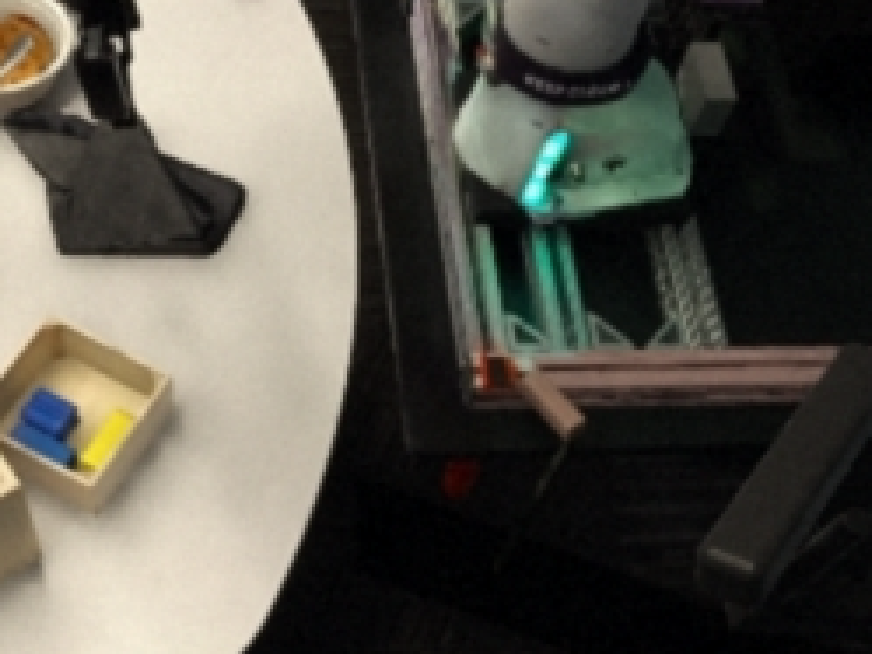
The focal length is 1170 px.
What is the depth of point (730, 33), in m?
1.264
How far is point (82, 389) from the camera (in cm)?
109.8
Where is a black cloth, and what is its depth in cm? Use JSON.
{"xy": [155, 218], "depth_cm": 116.3}
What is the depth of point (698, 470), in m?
2.000
